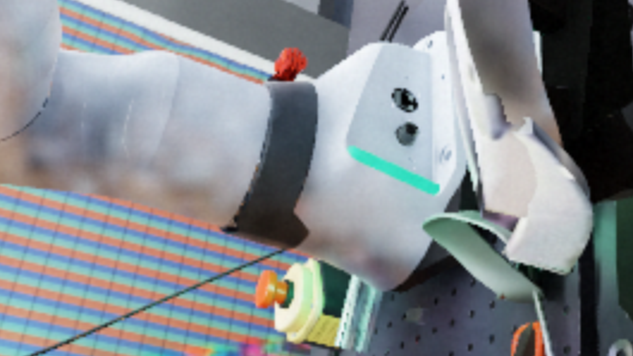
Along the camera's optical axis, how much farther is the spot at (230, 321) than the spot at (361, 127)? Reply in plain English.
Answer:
Depth-wise, the spot at (230, 321) exceeds the spot at (361, 127) by 79.0cm.
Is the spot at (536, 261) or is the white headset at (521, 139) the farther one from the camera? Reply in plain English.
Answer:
Of the two, the spot at (536, 261) and the white headset at (521, 139), the farther is the spot at (536, 261).
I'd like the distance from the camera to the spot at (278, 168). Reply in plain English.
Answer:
Seen from the camera, the spot at (278, 168) lies at a depth of 53.2cm.
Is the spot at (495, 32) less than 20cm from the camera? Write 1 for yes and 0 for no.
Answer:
0
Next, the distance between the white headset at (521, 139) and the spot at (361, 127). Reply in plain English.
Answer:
In the real scene, the white headset at (521, 139) and the spot at (361, 127) are separated by 27.9cm, point to point.
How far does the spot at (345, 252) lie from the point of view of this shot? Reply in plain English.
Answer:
The camera depth at the spot at (345, 252) is 57.4cm.
